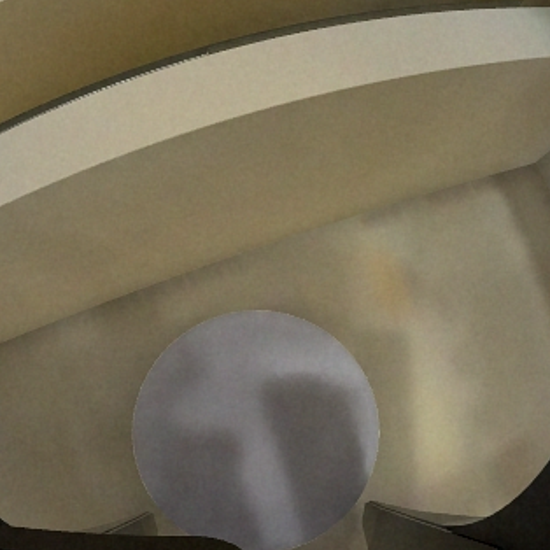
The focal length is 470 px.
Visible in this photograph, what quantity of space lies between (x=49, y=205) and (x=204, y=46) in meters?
0.092

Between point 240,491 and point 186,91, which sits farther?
point 240,491

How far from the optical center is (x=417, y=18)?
0.320 feet

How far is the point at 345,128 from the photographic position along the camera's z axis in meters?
0.108

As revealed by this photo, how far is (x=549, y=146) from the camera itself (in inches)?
7.02

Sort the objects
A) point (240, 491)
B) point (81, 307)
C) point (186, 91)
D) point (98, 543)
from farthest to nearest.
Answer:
1. point (81, 307)
2. point (240, 491)
3. point (186, 91)
4. point (98, 543)

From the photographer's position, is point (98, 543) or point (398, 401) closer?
point (98, 543)

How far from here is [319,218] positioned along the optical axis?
0.557ft

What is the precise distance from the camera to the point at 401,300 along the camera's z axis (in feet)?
0.578

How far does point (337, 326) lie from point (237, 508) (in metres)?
0.076

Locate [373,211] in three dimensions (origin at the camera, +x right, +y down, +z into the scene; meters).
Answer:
(0.040, -0.026, 0.184)

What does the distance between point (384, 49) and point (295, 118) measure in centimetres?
2.6

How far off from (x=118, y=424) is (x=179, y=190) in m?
0.097

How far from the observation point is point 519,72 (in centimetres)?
10.4

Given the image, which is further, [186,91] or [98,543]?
[186,91]

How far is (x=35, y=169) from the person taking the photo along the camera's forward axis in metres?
0.082

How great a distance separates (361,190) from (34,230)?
0.105m

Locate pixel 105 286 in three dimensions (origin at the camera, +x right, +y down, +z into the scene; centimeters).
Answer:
(-5.8, 0.3, 15.2)

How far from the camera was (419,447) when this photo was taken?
16.3 centimetres

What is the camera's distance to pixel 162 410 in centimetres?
13.2

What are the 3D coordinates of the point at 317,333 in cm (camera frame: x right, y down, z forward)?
(1.3, 1.8, 14.2)

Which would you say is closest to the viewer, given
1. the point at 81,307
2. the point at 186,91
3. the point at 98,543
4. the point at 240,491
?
the point at 98,543

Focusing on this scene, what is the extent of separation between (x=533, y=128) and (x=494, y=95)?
50 millimetres
